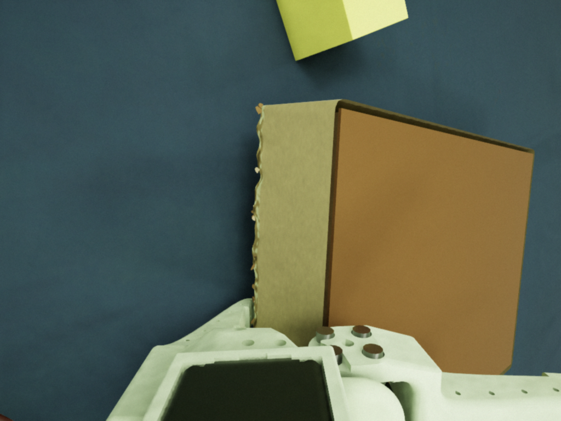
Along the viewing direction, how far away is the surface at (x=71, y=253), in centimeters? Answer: That's 14 cm.
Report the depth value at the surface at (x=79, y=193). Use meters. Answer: The surface at (x=79, y=193) sits about 0.14 m away.
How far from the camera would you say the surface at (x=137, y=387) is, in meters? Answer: Roughly 0.09 m from the viewpoint.
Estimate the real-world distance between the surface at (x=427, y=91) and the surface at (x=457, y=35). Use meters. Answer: Best guess: 0.05 m.
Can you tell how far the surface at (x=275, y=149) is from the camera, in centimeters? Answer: About 14 cm from the camera.
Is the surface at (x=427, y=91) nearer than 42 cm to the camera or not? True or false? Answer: True.
